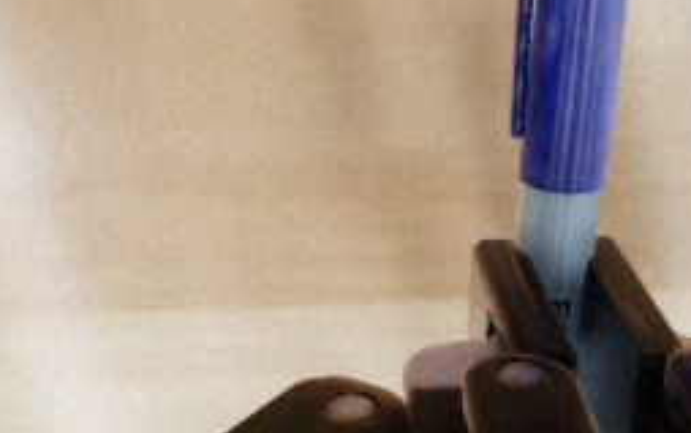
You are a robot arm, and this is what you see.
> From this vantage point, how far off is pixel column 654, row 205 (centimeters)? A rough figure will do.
20 cm.
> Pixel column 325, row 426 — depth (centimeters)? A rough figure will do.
12 cm.
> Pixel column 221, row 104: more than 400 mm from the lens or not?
No.
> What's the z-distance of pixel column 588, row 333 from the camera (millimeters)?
156 mm.
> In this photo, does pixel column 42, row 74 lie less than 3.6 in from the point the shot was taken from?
No.
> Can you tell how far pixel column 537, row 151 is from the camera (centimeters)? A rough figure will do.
15 cm.
